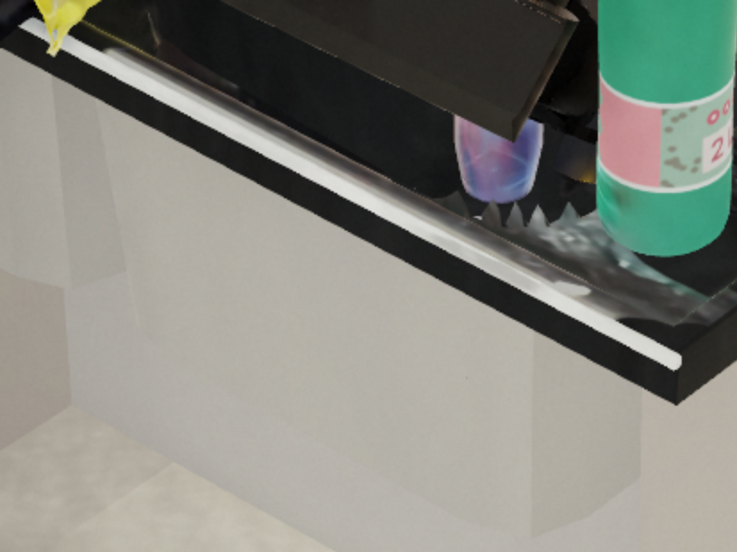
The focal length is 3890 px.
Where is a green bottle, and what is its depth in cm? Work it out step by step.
Location: (650, 161)
Edge pixels: (597, 126), (731, 128)
Size in pixels = √((731 - 597)² + (128 - 126)²) = 134 px
Actual size ≈ 8.5 cm
Distance = focal length × actual size / size in pixels = 3890 × 8.5 / 134 = 246.8 cm
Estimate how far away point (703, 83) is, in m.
2.429
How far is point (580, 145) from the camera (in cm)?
283.0
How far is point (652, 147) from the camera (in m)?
2.452
